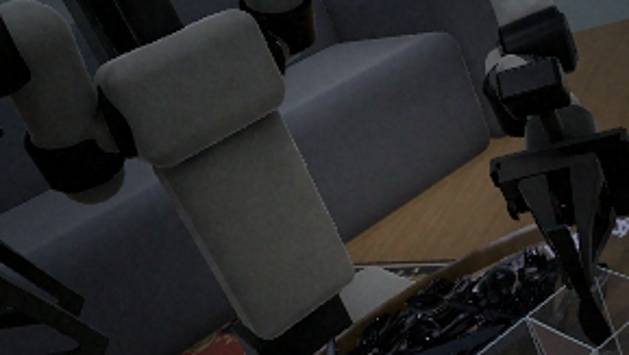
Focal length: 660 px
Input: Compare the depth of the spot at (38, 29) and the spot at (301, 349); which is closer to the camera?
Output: The spot at (38, 29).
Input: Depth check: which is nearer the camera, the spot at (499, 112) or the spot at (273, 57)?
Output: The spot at (499, 112).
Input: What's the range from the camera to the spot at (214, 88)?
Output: 0.795 m.
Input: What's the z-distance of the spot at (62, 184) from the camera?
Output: 0.800 m.
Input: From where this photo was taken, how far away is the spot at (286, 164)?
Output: 0.878 m.
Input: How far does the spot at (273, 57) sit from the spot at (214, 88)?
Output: 0.091 m.
